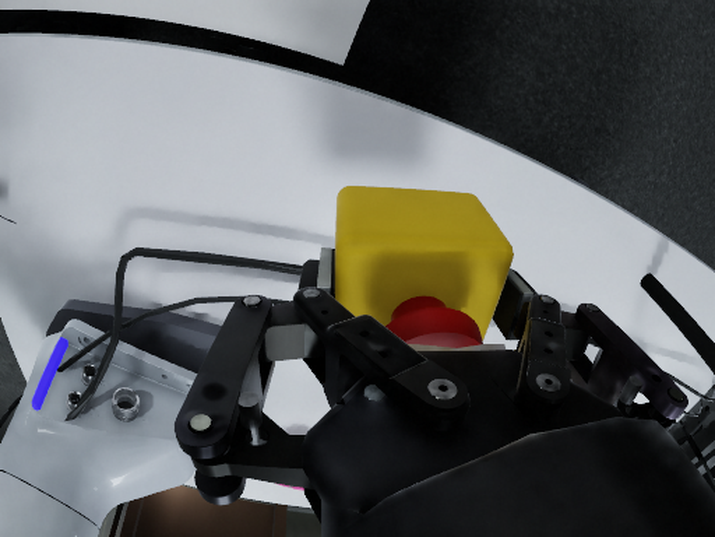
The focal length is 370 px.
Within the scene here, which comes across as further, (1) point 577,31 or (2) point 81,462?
(1) point 577,31

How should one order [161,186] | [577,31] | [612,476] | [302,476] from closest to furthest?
[612,476], [302,476], [161,186], [577,31]

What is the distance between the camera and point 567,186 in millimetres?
247

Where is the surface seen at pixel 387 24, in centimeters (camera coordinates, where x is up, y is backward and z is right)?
(60.5, -78.6, 7.5)

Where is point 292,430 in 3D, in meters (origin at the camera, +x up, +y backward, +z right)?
(-0.186, -0.397, -0.075)

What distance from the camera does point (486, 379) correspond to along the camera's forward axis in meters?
0.087

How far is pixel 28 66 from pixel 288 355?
0.287m

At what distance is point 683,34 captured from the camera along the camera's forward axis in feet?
2.373

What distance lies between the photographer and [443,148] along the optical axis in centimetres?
23.1

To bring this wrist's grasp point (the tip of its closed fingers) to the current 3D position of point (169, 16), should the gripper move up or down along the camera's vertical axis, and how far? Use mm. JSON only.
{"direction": "up", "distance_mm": 167}

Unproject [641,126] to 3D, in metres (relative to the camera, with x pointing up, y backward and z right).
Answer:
(0.472, -0.922, 0.946)

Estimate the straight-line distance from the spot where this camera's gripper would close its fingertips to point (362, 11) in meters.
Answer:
0.164

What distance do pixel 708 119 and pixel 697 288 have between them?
123.3 centimetres

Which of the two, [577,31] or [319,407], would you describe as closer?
[319,407]

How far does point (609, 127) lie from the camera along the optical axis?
0.932 m

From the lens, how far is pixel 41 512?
15.4cm

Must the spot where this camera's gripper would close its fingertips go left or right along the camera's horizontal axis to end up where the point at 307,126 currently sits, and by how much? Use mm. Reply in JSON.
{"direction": "left", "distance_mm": 55}

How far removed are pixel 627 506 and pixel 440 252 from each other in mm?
109

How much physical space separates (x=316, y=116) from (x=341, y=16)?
70 mm

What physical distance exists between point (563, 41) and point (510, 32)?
171mm

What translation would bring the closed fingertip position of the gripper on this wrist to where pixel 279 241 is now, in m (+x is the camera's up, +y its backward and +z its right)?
(0.019, -0.090, -0.080)

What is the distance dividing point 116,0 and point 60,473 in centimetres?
34.3

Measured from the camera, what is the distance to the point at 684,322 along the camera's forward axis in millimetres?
240

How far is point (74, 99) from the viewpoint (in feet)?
0.623

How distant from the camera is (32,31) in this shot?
475mm

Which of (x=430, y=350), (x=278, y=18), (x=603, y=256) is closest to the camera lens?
(x=430, y=350)

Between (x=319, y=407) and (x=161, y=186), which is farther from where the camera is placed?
(x=319, y=407)
